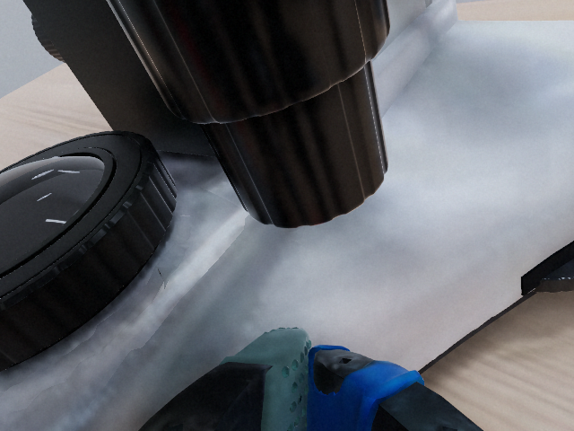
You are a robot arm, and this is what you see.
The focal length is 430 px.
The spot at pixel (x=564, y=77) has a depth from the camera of 0.131 m.
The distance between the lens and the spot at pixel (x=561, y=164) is 0.115 m.
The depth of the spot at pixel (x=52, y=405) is 0.071 m.
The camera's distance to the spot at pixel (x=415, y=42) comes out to 0.137 m.
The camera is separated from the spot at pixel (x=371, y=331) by 0.101 m.
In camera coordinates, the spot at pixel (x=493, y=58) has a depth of 0.141 m.
